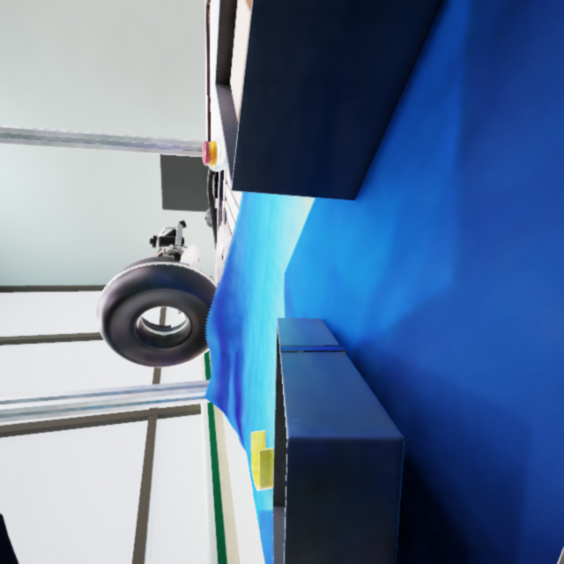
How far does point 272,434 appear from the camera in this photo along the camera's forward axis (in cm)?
37.9

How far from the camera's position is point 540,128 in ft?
0.298

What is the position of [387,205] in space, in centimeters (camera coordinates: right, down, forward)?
(5.2, -3.7, 16.1)

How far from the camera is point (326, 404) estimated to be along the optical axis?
10.9 cm

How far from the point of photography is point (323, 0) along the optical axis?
0.117 metres

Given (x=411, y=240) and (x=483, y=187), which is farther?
(x=411, y=240)

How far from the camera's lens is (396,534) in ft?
0.307

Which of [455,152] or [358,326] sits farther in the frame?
[358,326]

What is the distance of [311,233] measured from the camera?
25.7 cm

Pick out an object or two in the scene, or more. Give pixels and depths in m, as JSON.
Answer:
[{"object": "dark box", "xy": [328, 405], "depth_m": 0.108}]

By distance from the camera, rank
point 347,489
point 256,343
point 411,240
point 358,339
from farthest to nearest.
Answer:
point 256,343
point 358,339
point 411,240
point 347,489

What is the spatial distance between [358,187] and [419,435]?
12.7 centimetres

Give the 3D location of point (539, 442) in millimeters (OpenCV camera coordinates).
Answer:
(72, 45, 92)

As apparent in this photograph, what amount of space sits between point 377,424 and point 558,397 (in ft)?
0.156

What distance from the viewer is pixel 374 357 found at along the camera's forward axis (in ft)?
0.560

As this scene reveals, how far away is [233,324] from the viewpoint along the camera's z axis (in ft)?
1.908

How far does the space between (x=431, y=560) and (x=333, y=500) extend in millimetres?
79

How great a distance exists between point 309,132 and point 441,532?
0.177 metres
